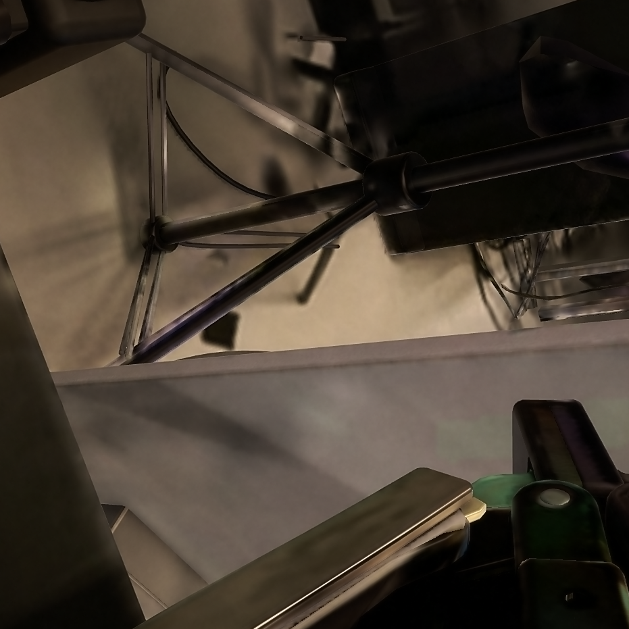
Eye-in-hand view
how far away is the spot at x=325, y=471 from the spot at x=236, y=541
(Unit: centimeters) Roughly is fine. Tell me briefly.
10 centimeters

how far away is the spot at x=142, y=450 from the spot at x=232, y=436
(Unit: centimeters) Roughly is fine. Tell me briefly.
6 centimeters

how far away is the spot at x=50, y=488 from the spot at x=386, y=478
(Unit: centimeters) Roughly is fine. Tell me briefly.
19 centimeters

Tell me the distance from the camera to the spot at x=50, y=488. (Unit: centimeters) Roughly is fine. Tell me briefly.
Depth: 12 centimeters.

Let me know the depth of the spot at x=142, y=450. (Unit: centimeters) Roughly is fine. Answer in a sentence.
It's about 37 centimeters away.

Can you tell me whether the spot at x=236, y=541 or the spot at x=232, y=436 is closer to the camera? Tell me briefly.
The spot at x=232, y=436.

Can you tell how far the spot at x=292, y=527 is from the camera (centimeters)? Roughly is fine. Tell me briefly.
About 36 centimeters.

